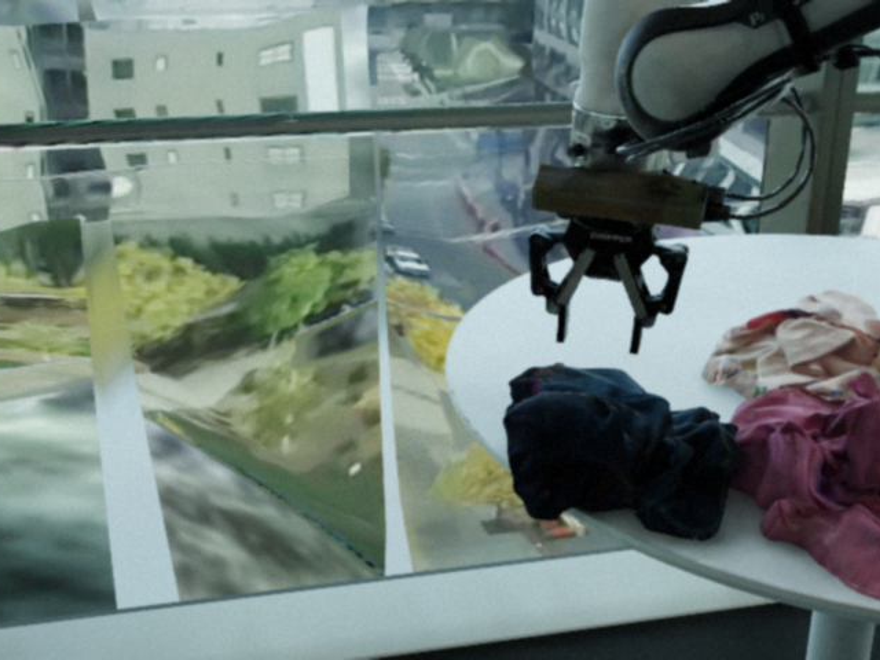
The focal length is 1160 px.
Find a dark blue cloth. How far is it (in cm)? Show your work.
Pixel: (612, 420)
Endpoints: (506, 434), (738, 465)
Apparent size = √((738 − 506)² + (465 − 434)²) = 234 px
Actual size ≈ 21.0 cm
Depth = focal length × actual size / apparent size = 1160 × 21.0 / 234 = 104.1 cm
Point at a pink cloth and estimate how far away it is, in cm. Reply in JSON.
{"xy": [866, 488], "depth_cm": 102.1}
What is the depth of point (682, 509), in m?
0.990
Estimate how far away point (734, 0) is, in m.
0.791
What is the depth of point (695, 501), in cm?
100.3
